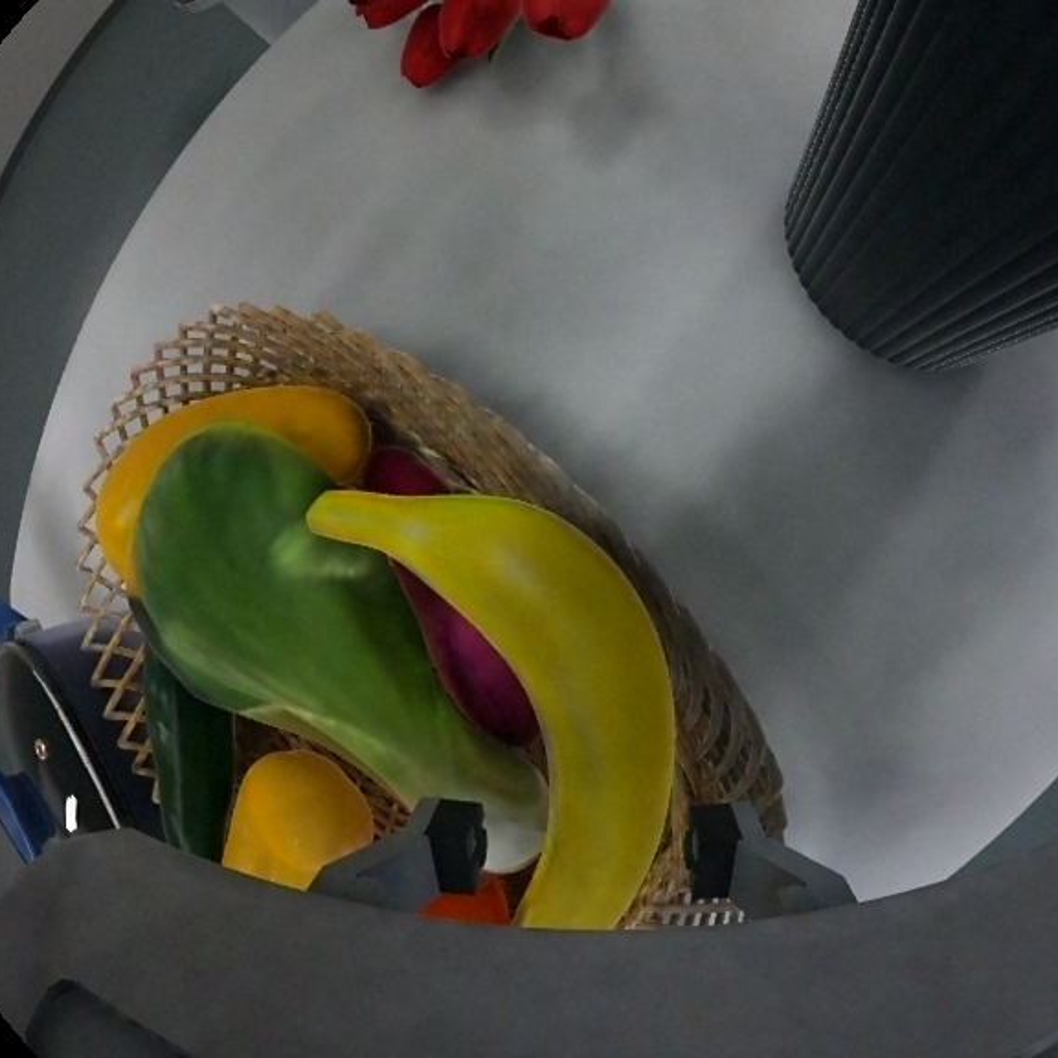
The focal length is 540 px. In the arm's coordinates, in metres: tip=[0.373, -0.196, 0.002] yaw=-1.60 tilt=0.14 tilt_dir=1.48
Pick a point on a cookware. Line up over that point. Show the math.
Cookware: pixel (78, 787)
Going straight down, the gripper lands at: (589, 808)
Gap right in the image ≈ -0.238 m
Gap up in the image ≈ -0.049 m (as if seen from straight overhead; perspective puts the point's pixel above the landing spot)
Image right, in the arm's axes = (cos(yaw), sin(yaw)) = (cos(-1.60), sin(-1.60)) = (-0.029, -1.000)
Image up, in the arm's axes = (-sin(yaw), cos(yaw)) = (1.000, -0.029)
Move = gap right × image right + gap up × image up = -0.238 × (-0.029, -1.000) + (-0.049) × (1.000, -0.029) = (-0.042, 0.239) m
Target = tip + move = (0.373, -0.196) + (-0.042, 0.239) = (0.331, 0.043) m
Distance to move = √((-0.042)² + 0.239²) = 0.243 m
Lined up already (within 0.02 m)? 0.243 ≥ 0.02, so no
